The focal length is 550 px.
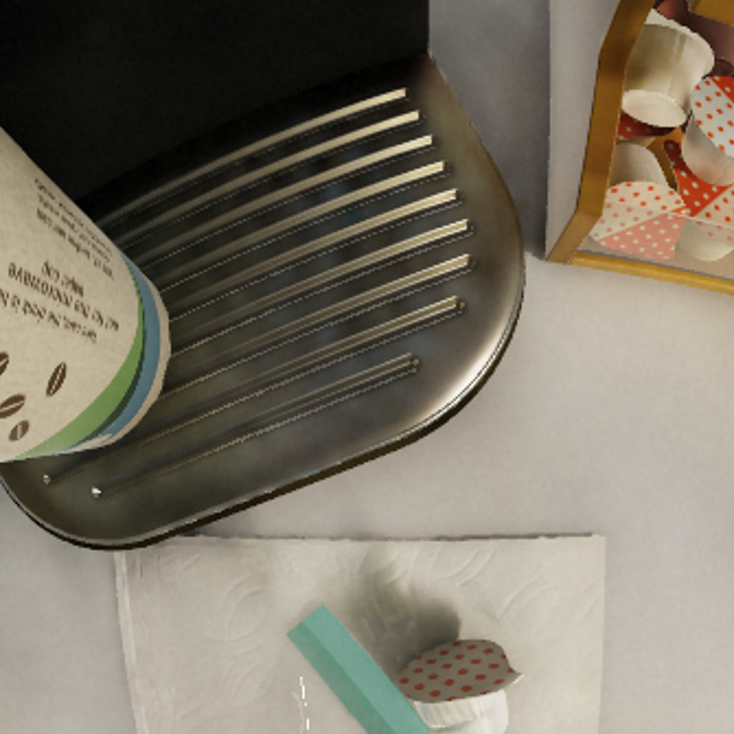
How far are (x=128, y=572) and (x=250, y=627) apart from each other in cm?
5.1

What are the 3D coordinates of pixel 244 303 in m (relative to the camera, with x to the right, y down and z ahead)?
(-0.036, -0.019, 0.158)

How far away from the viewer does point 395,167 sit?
0.525 ft

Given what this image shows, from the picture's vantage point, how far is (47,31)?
0.338 feet

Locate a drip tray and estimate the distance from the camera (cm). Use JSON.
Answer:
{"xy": [325, 310], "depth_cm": 15.5}

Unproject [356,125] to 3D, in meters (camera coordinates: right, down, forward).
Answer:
(-0.004, -0.076, 0.164)

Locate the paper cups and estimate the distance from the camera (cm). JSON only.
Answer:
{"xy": [20, 356], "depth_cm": 8.5}

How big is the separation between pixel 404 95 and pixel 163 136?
0.261 ft

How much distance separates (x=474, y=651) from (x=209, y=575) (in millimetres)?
97

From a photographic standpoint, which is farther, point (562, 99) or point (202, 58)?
point (562, 99)

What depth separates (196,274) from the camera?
16.2 cm

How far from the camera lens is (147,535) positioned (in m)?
0.153

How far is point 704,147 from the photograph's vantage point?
142mm

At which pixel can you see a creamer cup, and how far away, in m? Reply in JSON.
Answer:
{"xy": [456, 708], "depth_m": 0.141}

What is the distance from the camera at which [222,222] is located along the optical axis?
0.165 meters

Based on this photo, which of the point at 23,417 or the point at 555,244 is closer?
the point at 23,417

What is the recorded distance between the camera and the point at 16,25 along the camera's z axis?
0.096 m

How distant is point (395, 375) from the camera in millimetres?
152

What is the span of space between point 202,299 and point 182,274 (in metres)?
0.011

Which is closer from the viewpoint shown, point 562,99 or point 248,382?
point 248,382
